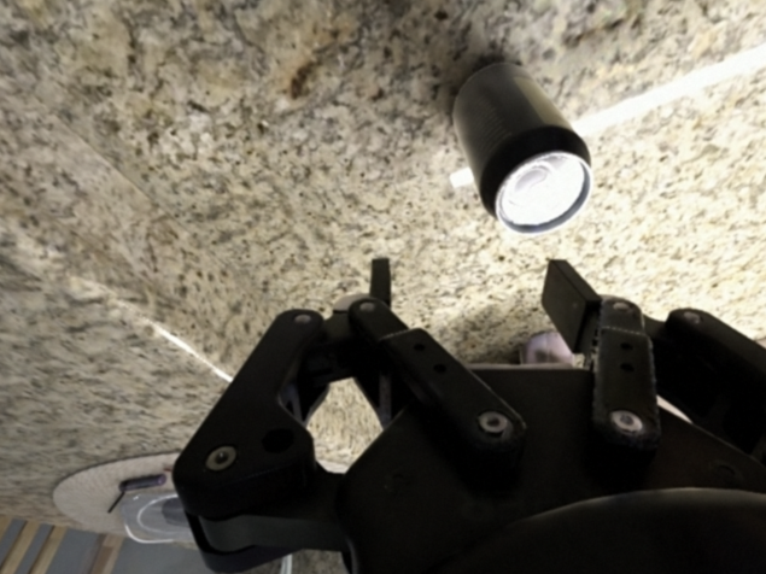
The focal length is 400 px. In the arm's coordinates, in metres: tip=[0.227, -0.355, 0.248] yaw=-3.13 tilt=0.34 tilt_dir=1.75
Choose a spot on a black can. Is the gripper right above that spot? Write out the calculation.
Black can: at (508, 145)
Going straight down, the gripper lands at: (416, 93)
Gap right in the picture ≈ 0.038 m
Gap up in the picture ≈ 0.016 m (as if seen from straight overhead; perspective puts the point's pixel below the landing spot)
Picture right, in the arm's axes = (cos(yaw), sin(yaw)) = (cos(-3.13), sin(-3.13)) = (-1.000, -0.012)
Picture up, in the arm's axes = (-sin(yaw), cos(yaw)) = (0.012, -1.000)
Move = gap right × picture right + gap up × picture up = 0.038 × (-1.000, -0.012) + 0.016 × (0.012, -1.000) = (-0.038, -0.016) m
New position = tip + move = (0.227, -0.355) + (-0.038, -0.016) = (0.189, -0.371) m
Length of the move = √((-0.038)² + (-0.016)²) = 0.041 m
Lined up (within 0.02 m)? 0.041 ≥ 0.02, so no
